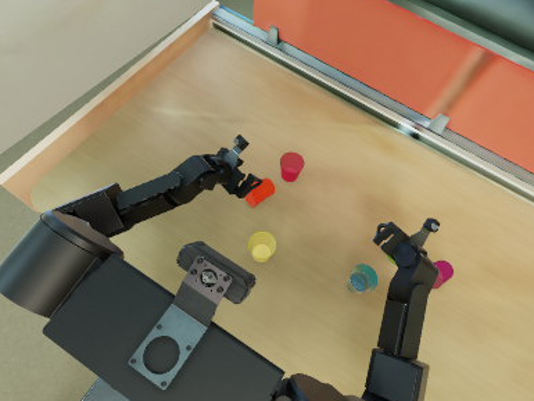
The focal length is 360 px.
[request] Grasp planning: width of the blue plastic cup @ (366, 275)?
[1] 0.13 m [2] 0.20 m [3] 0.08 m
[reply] 3
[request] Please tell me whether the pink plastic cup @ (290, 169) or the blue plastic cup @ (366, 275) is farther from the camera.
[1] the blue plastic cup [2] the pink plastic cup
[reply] 2
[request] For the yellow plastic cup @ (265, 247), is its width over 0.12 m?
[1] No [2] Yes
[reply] 1
